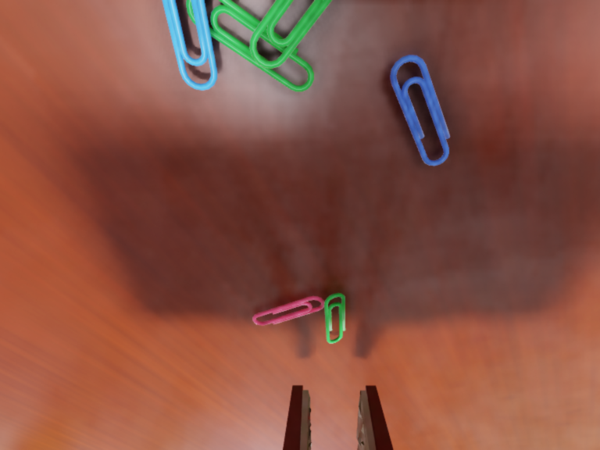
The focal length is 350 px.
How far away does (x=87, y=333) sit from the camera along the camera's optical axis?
0.141 meters

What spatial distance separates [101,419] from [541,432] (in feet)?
0.793

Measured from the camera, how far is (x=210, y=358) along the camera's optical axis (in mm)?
151

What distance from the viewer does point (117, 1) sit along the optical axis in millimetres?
70

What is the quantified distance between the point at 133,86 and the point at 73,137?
2.2cm

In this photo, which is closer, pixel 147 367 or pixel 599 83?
pixel 599 83

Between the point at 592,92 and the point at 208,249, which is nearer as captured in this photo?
the point at 592,92

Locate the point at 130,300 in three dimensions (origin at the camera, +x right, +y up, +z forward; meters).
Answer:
(-0.059, -0.027, 0.128)

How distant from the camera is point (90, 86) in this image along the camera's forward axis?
8.0 centimetres

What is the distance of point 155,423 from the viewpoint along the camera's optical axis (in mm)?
194

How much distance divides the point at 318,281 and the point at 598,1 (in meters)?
0.096

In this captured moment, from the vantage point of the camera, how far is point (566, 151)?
0.086 meters

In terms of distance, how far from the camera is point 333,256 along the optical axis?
11.1 cm

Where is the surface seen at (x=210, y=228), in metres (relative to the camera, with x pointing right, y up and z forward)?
(-0.026, -0.001, 0.105)

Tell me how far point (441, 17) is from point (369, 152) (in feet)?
0.104

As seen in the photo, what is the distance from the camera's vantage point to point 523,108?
7.9cm

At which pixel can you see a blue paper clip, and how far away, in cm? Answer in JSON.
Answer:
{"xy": [202, 17], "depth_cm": 6.6}

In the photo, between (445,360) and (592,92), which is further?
(445,360)

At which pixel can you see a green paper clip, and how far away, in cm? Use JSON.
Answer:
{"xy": [327, 312], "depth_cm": 12.2}
